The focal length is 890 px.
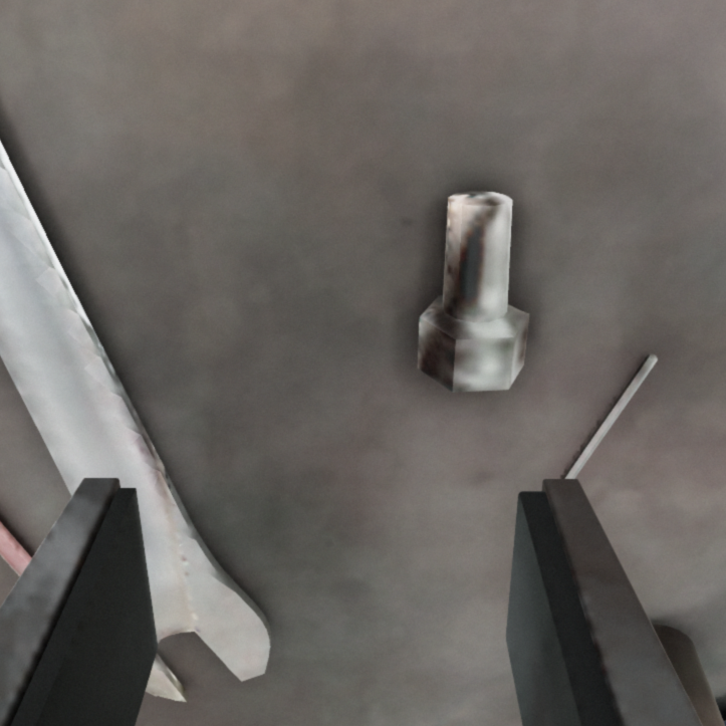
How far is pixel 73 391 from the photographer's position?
0.477ft

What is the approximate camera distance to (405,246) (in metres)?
0.14

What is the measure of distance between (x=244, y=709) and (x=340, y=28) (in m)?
0.14

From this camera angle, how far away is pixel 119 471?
0.504ft

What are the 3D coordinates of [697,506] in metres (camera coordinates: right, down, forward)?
(0.060, 0.026, 0.159)

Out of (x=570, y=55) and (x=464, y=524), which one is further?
(x=464, y=524)

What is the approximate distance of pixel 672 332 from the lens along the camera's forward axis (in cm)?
14.2

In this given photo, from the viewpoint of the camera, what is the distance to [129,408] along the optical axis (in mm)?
149

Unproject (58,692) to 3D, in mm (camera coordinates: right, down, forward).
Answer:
(-26, 28, 76)

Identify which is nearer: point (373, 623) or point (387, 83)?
point (387, 83)

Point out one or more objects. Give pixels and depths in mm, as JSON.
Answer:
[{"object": "small nail", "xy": [581, 456], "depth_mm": 152}, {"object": "thin red rod", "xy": [20, 559], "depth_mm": 166}, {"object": "silver open end wrench", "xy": [48, 305], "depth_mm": 138}, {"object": "short silver bolt", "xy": [475, 333], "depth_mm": 128}]

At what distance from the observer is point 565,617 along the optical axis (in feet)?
0.27

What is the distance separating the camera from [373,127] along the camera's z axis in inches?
5.00

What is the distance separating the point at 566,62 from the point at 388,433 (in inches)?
2.61

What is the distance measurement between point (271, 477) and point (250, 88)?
0.224 feet

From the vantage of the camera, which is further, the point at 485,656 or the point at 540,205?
the point at 485,656

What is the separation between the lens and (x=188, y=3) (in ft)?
0.39

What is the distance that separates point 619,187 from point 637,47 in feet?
0.06
